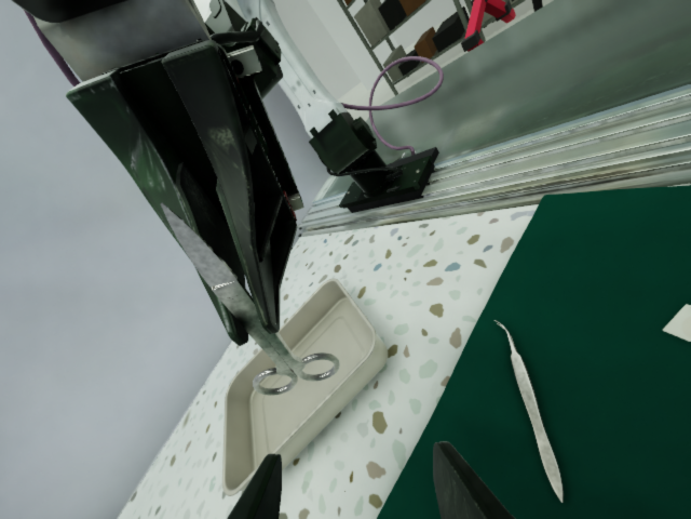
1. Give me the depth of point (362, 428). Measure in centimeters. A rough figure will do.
The camera sees point (362, 428) at a depth of 28 centimeters.
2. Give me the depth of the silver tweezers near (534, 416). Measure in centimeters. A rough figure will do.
The camera sees the silver tweezers near (534, 416) at a depth of 19 centimeters.
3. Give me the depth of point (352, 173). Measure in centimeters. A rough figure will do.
The camera sees point (352, 173) at a depth of 47 centimeters.
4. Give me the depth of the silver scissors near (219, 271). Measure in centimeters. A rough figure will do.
The camera sees the silver scissors near (219, 271) at a depth of 11 centimeters.
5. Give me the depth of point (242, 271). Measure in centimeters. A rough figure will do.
The camera sees point (242, 271) at a depth of 16 centimeters.
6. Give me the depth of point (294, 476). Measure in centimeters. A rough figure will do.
The camera sees point (294, 476) at a depth of 30 centimeters.
